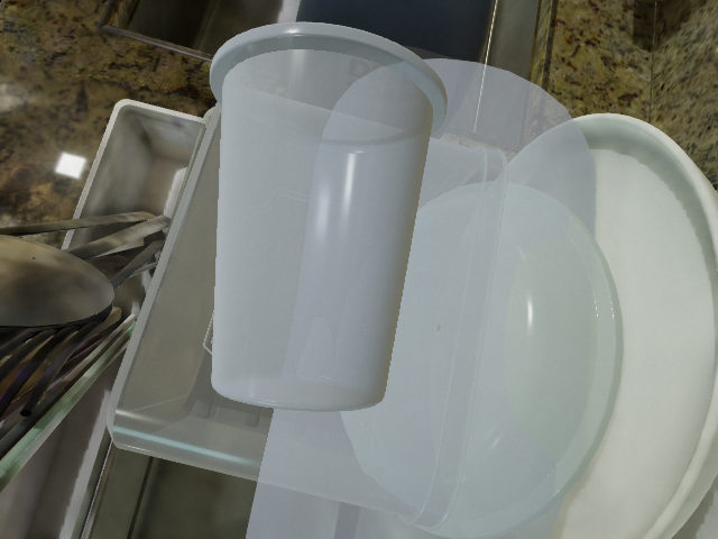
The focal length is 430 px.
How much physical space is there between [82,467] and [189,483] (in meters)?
0.066

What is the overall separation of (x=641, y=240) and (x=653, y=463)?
0.078m

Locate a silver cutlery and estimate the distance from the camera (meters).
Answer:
[52, 279], 0.119 meters

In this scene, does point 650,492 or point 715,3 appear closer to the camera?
point 650,492

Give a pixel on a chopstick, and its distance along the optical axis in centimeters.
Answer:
(11,462), 13.1 centimeters

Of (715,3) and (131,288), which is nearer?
(131,288)

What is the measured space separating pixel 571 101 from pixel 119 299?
0.441 metres

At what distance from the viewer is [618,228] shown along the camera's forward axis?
0.578ft

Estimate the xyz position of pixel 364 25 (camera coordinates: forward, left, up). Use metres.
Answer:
(0.211, -0.002, 0.119)

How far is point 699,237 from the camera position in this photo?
0.140 meters

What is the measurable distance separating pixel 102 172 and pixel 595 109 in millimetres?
443

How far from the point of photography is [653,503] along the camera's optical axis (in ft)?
0.444

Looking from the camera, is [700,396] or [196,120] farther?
[196,120]

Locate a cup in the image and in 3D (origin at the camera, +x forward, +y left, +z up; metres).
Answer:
[295, 129], at (0.108, 0.016, 0.035)

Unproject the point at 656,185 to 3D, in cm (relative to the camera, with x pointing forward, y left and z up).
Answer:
(16.2, -11.2, 3.1)

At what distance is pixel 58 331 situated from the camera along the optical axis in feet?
0.421

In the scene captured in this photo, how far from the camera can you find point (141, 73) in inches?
14.50

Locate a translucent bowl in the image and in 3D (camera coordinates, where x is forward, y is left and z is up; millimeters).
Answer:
[561,321], at (163, -77, -20)

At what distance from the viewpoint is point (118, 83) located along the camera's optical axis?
1.191 feet

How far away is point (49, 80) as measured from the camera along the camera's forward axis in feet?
1.163

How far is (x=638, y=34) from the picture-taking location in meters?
0.468

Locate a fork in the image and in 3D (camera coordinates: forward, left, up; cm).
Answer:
(38, 358), at (10.7, 7.9, -2.2)
